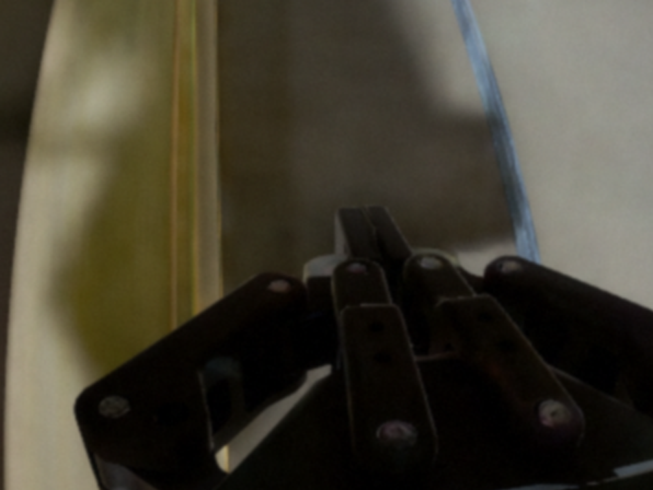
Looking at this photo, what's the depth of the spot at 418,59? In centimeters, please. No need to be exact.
About 20cm.

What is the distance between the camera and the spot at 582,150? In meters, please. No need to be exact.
About 0.20m.

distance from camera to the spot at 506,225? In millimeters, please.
About 180mm.

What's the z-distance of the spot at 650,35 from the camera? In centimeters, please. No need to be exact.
About 21cm.

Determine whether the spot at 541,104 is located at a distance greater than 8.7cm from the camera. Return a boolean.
True

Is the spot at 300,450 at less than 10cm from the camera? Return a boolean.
True

